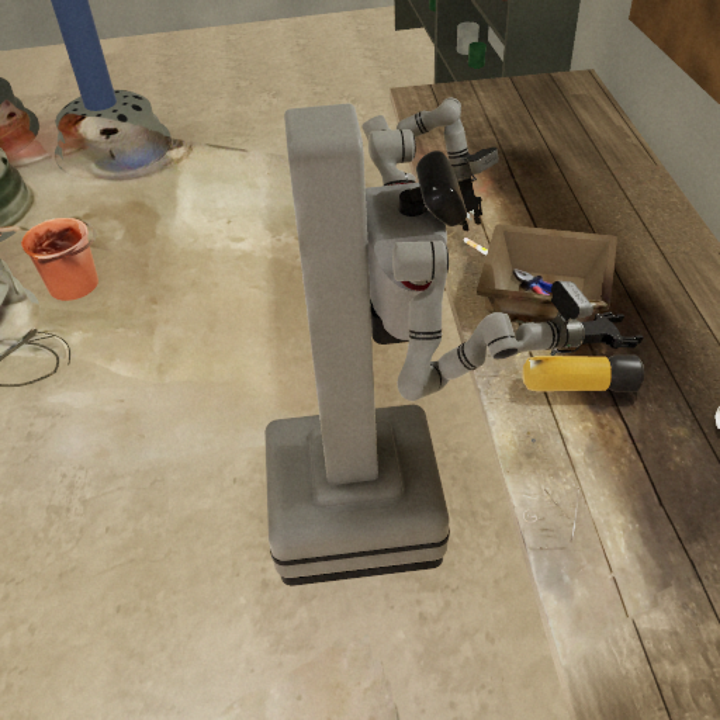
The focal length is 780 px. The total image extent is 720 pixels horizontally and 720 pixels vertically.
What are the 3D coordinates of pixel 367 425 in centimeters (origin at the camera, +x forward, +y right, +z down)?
(219.2, 2.2, 18.4)

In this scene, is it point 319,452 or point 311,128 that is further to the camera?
point 319,452

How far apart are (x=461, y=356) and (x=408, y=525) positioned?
2.925ft

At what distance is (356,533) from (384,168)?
3.488 ft

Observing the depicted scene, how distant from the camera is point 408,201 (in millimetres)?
1773

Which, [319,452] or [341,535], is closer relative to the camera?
[341,535]

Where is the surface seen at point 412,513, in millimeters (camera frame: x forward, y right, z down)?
(2331, 158, 460)

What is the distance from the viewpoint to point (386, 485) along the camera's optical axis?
2359mm

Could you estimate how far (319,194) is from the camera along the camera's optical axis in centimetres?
164.5

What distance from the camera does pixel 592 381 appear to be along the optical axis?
71.88 inches

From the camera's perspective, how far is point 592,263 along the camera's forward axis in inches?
84.58

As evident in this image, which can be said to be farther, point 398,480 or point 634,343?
point 398,480

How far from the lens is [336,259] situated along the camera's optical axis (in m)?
1.770

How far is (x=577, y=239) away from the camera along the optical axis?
7.001ft

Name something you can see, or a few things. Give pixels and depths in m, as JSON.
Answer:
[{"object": "orange bucket", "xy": [66, 255], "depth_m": 3.399}]

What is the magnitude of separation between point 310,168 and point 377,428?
1118 mm

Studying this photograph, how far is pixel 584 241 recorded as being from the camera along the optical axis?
213.1 cm

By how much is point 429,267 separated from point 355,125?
335 millimetres
